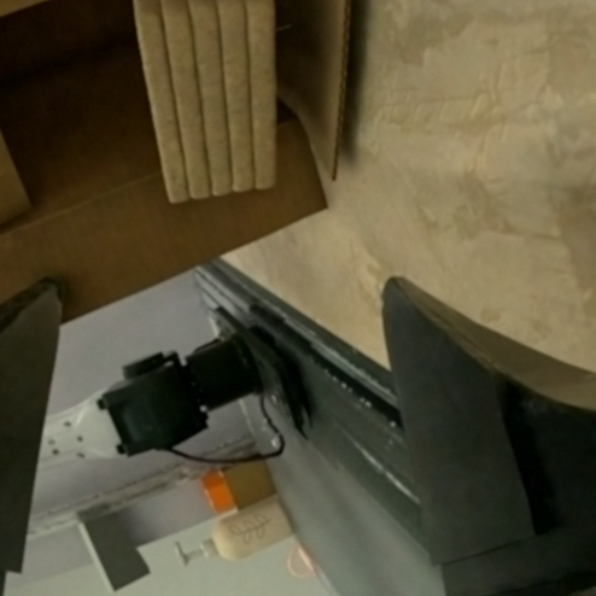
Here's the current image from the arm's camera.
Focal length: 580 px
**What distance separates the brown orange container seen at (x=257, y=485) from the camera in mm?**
938 millimetres.

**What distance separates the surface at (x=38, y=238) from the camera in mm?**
260 millimetres.

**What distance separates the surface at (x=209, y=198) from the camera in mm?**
294 millimetres.

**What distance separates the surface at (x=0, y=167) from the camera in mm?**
230 millimetres.

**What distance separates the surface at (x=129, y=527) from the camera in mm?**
923 millimetres.

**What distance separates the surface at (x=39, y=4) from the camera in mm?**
293 millimetres.

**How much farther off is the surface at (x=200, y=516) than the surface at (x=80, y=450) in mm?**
459 millimetres.

